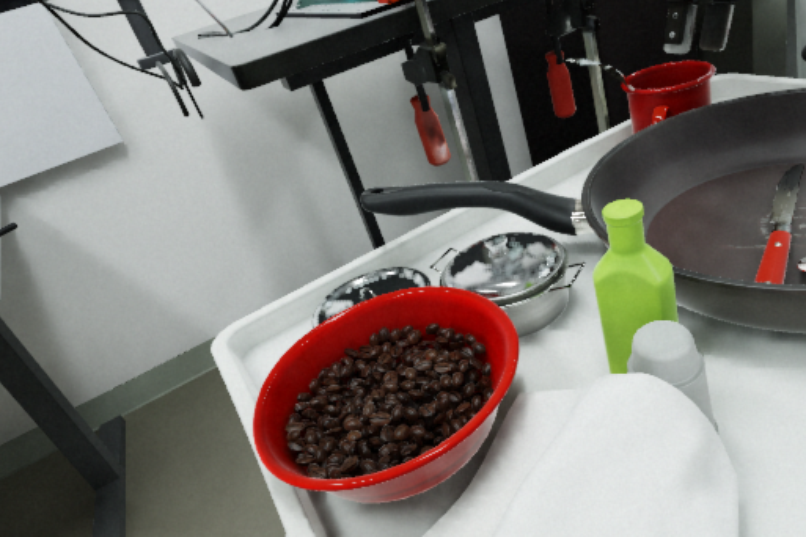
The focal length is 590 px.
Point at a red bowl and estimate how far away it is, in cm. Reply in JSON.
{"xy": [283, 398], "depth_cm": 37.1}
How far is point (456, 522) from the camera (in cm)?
30.2
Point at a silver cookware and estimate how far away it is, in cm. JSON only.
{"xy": [473, 266], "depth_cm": 43.6}
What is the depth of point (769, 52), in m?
1.584
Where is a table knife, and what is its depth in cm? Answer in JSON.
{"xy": [783, 206], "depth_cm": 47.1}
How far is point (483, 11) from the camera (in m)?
0.734
